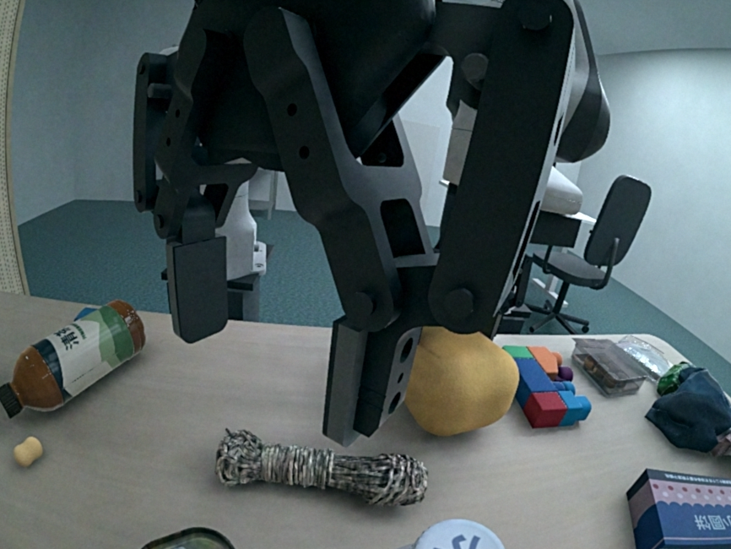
nearer of the amber tea bottle seen at (81, 356) and the colourful toy building blocks seen at (541, 379):
amber tea bottle
the spot at (309, 131) depth (from camera) (cm):
6.1
estimated 3D distance, the amber tea bottle seen at (81, 356) to the dark blue cloth seen at (690, 423) (cm):
71.2
estimated 3D distance, the spot at (309, 131) to the colourful toy building blocks seen at (541, 379) (cm):
43.3
true distance the spot at (208, 260) to the spot at (350, 25) (cm):
9.1
range to the dark blue cloth seen at (690, 423) (cm):
30.9
